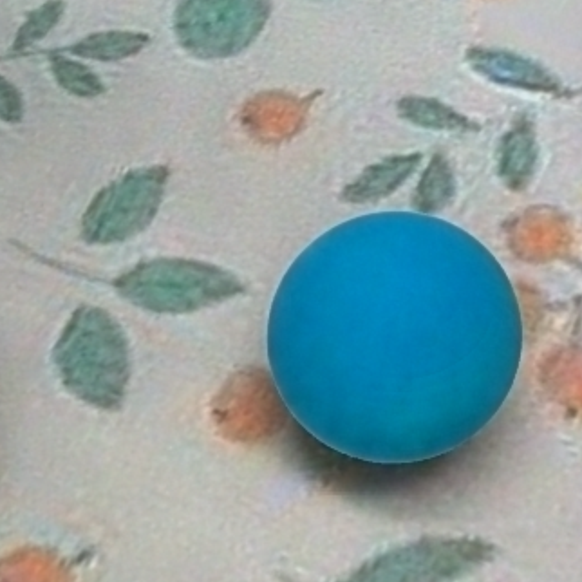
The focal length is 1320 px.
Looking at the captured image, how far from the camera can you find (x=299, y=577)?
0.336 metres

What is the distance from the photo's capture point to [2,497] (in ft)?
1.145

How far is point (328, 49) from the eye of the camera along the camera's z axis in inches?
16.66

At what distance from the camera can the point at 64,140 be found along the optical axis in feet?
1.341

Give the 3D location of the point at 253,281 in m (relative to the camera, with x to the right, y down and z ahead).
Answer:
(-0.011, -0.003, 0.382)

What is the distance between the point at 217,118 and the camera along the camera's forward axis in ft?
1.349

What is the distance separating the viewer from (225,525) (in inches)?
13.53

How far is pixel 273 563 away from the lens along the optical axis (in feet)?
1.109

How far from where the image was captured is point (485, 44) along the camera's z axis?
1.384 feet
